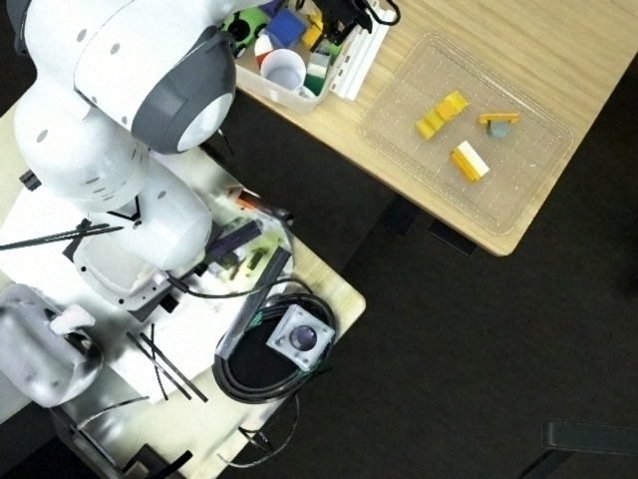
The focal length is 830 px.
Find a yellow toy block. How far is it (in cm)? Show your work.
Position in the image: (425, 129)
Opposite edges: (420, 132), (462, 96)
Apparent size = √((462 - 420)² + (132 - 96)²) = 55 px
Actual size ≈ 9.5 cm
Depth = focal length × actual size / apparent size = 830 × 9.5 / 55 = 143.4 cm
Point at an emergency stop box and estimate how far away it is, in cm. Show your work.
Position in the image: (295, 338)
Opposite edges: (277, 322), (321, 352)
Apparent size = √((321 - 277)² + (352 - 322)²) = 53 px
Actual size ≈ 8.8 cm
Depth = focal length × actual size / apparent size = 830 × 8.8 / 53 = 137.8 cm
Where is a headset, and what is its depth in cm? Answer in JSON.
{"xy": [61, 353], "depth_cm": 124.5}
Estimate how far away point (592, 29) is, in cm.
145.0
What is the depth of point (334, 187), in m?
2.224
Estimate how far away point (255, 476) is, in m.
2.140
